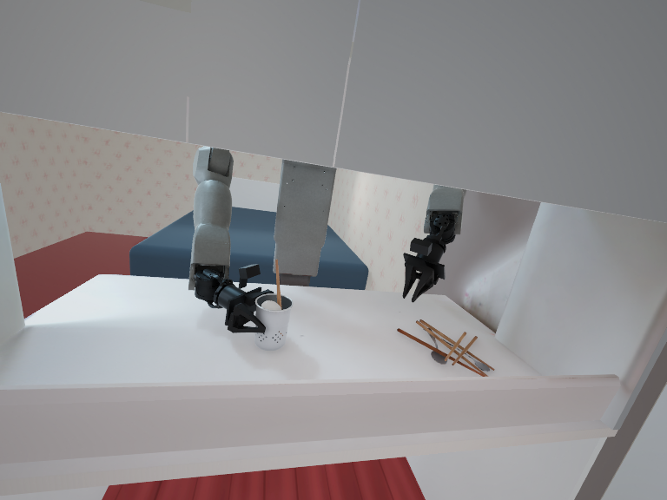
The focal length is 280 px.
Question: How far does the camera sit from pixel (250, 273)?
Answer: 627 mm

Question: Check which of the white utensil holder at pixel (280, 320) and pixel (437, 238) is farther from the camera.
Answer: pixel (437, 238)

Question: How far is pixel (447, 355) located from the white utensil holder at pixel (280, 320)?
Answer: 403 mm

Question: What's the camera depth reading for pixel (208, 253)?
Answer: 712 mm

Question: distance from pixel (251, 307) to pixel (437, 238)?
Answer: 490 mm

